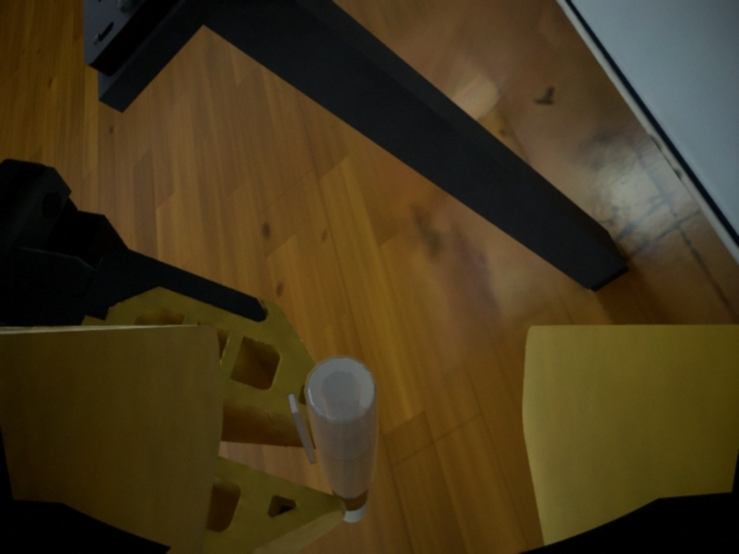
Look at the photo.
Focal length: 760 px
### From the camera, how far is pixel (141, 433)? Report lengths in m. No need to be exact.
The camera is 0.06 m from pixel (141, 433).

### I'm trying to figure out if pixel (501, 158) or pixel (144, 516) is closer to the camera. Which?
It's pixel (144, 516).

### dist pixel (170, 284) to pixel (141, 433)? Report lengths in m. No need to be exact.
Just about 0.12 m.

### pixel (170, 284) vs pixel (510, 205), which is further away
That's pixel (510, 205).

### Tell me which of pixel (245, 345) and pixel (549, 423) sits nearer to the lens.
Pixel (549, 423) is nearer.

